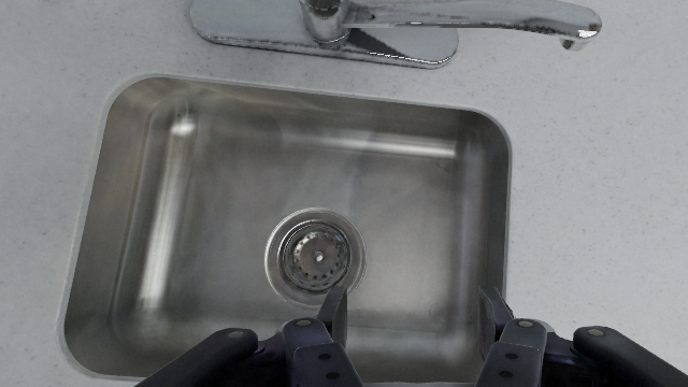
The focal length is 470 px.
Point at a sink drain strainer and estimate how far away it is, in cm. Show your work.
Pixel: (314, 253)
Opposite edges: (281, 256), (350, 256)
Apparent size = 350 - 281 = 69 px
Physical size ~ 8.2 cm
Distance from the camera = focal length * physical size / apparent size = 470 * 8.2 / 69 = 55.9 cm
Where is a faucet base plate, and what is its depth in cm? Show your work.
Pixel: (220, 13)
Opposite edges: (190, 9), (458, 40)
Apparent size = sqrt((458 - 190)**2 + (40 - 9)**2) = 270 px
Physical size ~ 25.4 cm
Distance from the camera = focal length * physical size / apparent size = 470 * 25.4 / 270 = 44.2 cm
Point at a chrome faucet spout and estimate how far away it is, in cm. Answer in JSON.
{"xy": [403, 11], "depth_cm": 37.8}
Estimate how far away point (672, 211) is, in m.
0.46
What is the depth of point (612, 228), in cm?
44.9
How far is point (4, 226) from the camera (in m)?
0.40
